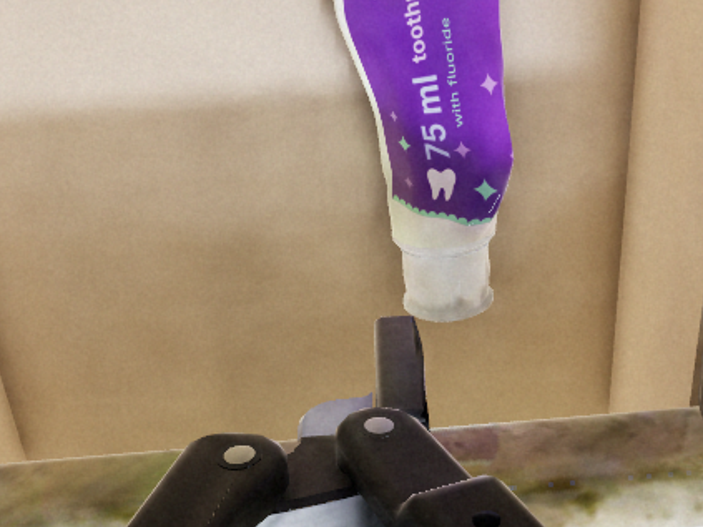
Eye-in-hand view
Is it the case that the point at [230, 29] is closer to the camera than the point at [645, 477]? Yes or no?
No

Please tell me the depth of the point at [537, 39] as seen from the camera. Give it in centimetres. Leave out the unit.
29.4

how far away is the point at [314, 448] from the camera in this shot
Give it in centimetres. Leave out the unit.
13.0

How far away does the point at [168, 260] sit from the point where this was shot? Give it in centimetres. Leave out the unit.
32.7

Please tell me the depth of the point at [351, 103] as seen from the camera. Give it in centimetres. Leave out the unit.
30.2

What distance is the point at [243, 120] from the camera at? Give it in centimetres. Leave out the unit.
30.4

